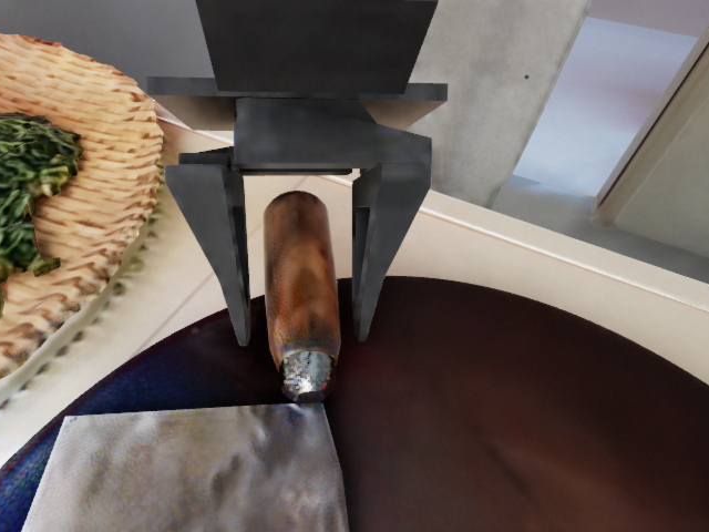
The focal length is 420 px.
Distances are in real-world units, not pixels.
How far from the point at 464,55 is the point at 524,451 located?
15.49 inches

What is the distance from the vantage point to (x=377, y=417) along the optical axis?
17.8 centimetres

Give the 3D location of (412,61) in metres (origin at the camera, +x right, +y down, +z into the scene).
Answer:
(0.012, -0.042, 0.087)

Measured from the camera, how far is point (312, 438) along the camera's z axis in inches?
6.14

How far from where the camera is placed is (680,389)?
20.4 cm

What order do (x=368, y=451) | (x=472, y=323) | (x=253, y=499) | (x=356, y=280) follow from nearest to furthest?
1. (x=253, y=499)
2. (x=368, y=451)
3. (x=356, y=280)
4. (x=472, y=323)

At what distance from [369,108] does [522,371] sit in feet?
0.454

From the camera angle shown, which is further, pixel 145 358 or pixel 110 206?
pixel 110 206

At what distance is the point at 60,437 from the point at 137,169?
23.3 cm

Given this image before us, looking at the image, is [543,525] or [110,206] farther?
[110,206]

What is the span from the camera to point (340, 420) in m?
0.175

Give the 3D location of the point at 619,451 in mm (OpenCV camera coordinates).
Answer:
(109, 77, 180)

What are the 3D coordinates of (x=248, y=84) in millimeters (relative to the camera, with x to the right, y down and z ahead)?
(-23, -40, 89)

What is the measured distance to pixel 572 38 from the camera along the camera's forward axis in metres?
0.392

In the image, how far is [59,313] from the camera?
21.9cm

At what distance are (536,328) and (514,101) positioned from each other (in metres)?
0.309

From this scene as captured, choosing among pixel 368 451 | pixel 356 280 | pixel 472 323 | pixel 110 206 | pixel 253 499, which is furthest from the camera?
pixel 110 206

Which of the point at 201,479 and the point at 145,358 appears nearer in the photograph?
the point at 201,479

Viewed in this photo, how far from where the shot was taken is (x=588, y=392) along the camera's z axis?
19.7cm

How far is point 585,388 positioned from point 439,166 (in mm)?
377

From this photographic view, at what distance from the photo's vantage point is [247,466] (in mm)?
147

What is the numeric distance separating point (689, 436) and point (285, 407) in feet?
0.569

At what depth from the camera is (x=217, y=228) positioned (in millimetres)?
146
